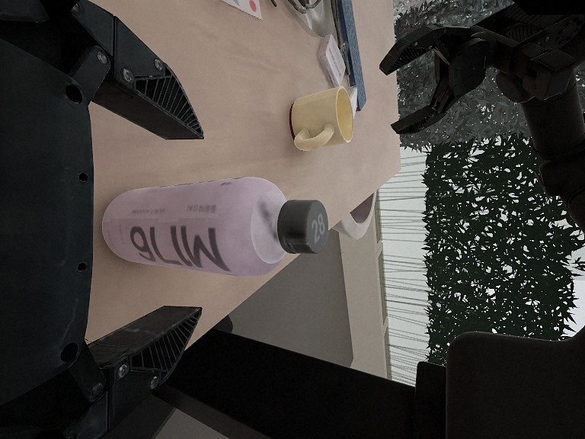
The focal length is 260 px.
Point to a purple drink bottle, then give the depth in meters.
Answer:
[183, 232], 0.149 meters

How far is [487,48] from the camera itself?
0.366 metres

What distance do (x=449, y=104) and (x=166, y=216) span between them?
48.8 centimetres

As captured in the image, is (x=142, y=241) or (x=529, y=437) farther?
(x=529, y=437)

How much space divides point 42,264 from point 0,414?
50 millimetres

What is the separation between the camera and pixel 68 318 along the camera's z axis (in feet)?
0.220

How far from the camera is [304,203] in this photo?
136 mm

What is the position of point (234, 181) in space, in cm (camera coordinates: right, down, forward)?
(-3.3, -2.2, 14.9)

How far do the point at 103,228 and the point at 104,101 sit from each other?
4.55 inches

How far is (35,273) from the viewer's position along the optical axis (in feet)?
0.195

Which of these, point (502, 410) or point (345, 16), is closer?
point (502, 410)

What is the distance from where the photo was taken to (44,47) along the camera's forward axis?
0.271 ft

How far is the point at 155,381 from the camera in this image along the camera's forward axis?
0.120 m

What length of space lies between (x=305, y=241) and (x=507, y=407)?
0.918 ft

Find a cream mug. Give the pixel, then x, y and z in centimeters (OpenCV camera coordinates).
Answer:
(328,119), at (5.8, -16.1, 41.9)

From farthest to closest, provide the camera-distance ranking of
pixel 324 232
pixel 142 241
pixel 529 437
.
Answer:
pixel 529 437 → pixel 142 241 → pixel 324 232

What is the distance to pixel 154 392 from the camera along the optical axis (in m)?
0.681

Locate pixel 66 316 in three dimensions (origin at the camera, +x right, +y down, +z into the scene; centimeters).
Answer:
(-5.8, 2.5, 6.7)

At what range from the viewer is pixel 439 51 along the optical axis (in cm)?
36.9
